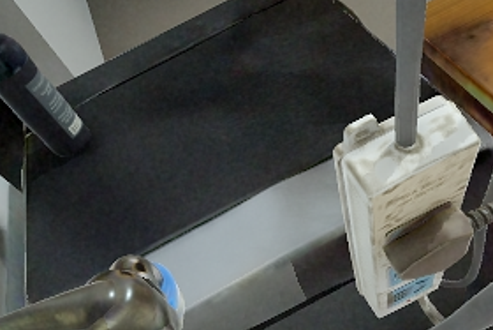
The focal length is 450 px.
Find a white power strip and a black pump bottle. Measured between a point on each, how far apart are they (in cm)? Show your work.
White power strip: pixel (367, 172), depth ≈ 17.1 cm
Black pump bottle: pixel (34, 92), depth ≈ 56.9 cm
Difference across the image ≈ 37.3 cm
Depth difference = 56.9 - 17.1 = 39.8 cm
Straight-line distance = √(difference across the image² + depth difference²) = √(37.3² + 39.8²) = 54.5 cm
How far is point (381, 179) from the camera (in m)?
0.168
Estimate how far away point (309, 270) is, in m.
0.501
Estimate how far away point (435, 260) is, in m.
0.206
